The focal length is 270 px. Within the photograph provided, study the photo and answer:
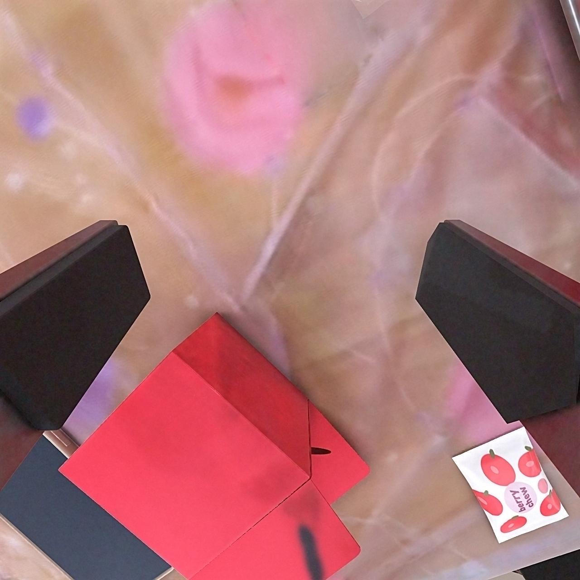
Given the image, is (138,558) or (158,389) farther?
(138,558)

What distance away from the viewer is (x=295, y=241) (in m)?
0.144

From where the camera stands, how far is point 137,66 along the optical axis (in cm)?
13.4

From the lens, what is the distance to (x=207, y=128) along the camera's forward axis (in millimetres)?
137

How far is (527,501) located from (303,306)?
0.550 ft

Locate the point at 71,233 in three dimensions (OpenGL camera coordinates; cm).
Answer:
(-12.1, 3.1, -14.9)

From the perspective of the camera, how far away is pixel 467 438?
0.518 feet

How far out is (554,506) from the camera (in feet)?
0.514

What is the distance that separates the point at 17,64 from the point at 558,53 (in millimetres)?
261

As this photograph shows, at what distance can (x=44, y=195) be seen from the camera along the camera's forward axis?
14.7 centimetres

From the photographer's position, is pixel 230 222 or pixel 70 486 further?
pixel 70 486

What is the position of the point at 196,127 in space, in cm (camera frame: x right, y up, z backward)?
(-4.7, 8.2, -13.7)

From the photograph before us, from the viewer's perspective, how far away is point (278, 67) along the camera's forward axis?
0.131 meters

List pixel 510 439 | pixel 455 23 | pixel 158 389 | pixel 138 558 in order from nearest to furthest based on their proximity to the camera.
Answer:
1. pixel 158 389
2. pixel 455 23
3. pixel 510 439
4. pixel 138 558

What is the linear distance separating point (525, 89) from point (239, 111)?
0.447ft

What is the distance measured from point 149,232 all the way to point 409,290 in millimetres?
144

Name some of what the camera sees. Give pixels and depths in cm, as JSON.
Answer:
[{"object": "open red box", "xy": [178, 434], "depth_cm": 10.5}, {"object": "white packet", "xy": [496, 488], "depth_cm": 15.4}]

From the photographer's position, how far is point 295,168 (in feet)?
0.452
